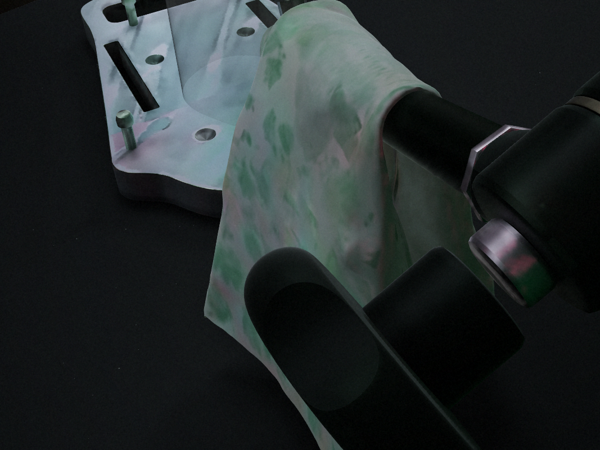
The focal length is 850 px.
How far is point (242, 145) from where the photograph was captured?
13.78 inches

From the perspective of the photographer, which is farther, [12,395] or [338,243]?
[12,395]

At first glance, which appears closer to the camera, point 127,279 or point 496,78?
point 127,279

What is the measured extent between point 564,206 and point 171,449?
271mm

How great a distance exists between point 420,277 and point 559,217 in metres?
0.03

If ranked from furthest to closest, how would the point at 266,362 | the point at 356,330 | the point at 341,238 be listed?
the point at 266,362 → the point at 341,238 → the point at 356,330

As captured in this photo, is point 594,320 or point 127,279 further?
point 127,279

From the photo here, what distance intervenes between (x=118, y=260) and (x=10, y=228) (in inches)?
3.05

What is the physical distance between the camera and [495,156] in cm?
19.8

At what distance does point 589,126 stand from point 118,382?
0.30m

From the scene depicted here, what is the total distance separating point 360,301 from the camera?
296 mm

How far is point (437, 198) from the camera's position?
30.8 cm

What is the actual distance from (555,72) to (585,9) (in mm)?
90

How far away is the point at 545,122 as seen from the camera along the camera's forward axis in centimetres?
18.2

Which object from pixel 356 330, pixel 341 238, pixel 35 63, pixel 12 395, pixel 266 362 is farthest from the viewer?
pixel 35 63

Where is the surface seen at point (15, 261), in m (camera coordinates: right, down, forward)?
(-0.164, 0.021, 0.486)

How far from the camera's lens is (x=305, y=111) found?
0.30 metres

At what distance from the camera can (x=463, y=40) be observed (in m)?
0.63

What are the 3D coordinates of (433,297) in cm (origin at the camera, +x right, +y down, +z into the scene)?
(2.7, 1.5, 17.5)

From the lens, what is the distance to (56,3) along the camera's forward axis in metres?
0.71

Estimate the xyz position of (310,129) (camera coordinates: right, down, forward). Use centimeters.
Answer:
(0.4, -3.4, 30.2)

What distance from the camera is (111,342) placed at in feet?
1.44

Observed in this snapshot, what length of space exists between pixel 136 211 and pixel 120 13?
21.9cm
